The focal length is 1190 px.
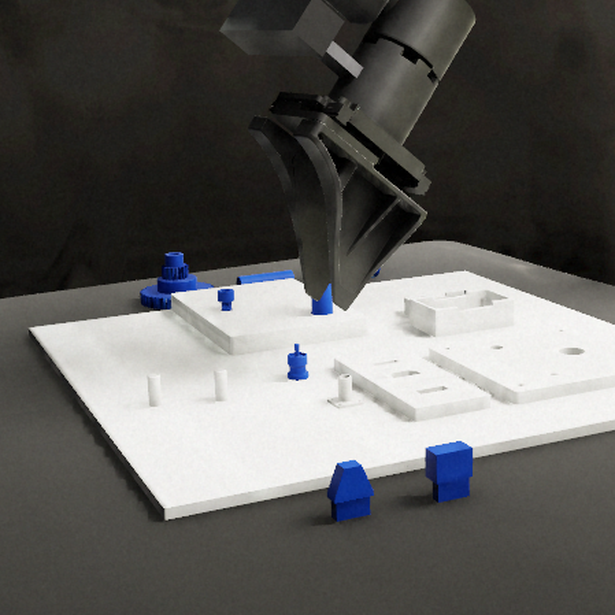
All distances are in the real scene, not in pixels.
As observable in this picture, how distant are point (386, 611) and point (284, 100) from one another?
0.37m

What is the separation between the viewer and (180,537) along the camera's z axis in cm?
55.5

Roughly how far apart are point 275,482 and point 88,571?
4.37 inches

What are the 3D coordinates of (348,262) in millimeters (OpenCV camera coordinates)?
(26, -28, 743)

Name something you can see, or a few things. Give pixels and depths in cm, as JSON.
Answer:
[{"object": "white task board", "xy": [404, 365], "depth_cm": 75.6}, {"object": "small blue block", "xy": [448, 478], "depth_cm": 57.8}]

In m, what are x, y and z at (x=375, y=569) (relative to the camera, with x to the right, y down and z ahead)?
(0.030, 0.113, 0.516)

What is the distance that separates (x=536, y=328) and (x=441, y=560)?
370 mm

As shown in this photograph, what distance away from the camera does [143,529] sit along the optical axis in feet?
1.86

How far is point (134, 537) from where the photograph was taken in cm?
55.8

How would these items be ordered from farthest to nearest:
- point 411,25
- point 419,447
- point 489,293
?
point 489,293
point 411,25
point 419,447

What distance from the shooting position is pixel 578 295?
981mm

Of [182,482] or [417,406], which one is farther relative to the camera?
[417,406]

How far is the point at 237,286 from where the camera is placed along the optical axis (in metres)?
0.97

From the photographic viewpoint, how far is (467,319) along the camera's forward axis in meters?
0.85

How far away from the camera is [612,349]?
2.531 ft

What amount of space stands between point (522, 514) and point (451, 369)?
0.21 metres

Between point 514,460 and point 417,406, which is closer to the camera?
point 514,460

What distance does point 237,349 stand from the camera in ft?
2.70
